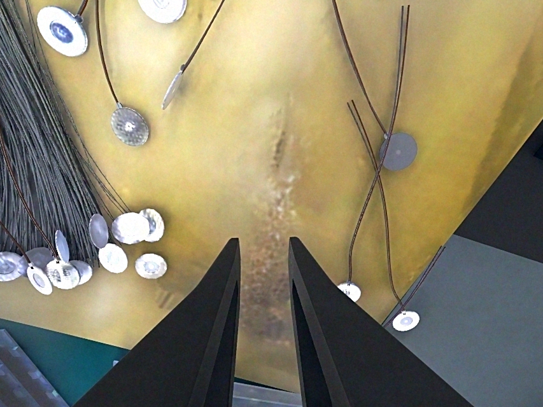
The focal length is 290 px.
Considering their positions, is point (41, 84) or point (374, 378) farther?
point (41, 84)

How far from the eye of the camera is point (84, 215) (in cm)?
13.6

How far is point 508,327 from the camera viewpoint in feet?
3.980

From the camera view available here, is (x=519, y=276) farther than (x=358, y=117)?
Yes

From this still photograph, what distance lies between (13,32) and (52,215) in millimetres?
74

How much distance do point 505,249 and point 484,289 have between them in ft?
1.612

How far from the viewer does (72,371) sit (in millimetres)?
210

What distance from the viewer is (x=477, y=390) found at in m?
1.422

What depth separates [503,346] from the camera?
1.269 meters

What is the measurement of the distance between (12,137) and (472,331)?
157.3cm

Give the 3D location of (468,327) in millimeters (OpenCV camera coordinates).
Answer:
(829, 523, 1221)

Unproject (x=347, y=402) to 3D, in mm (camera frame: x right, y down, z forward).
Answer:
(11, 30, 44)

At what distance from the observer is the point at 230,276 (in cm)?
8.1

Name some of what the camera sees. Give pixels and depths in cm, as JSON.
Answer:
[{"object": "white disc", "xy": [345, 288], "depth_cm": 16.0}]

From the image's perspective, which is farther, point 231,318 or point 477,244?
point 477,244

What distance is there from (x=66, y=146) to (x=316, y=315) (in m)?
0.121

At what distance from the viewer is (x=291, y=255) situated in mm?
98

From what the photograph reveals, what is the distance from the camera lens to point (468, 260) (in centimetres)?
105.8
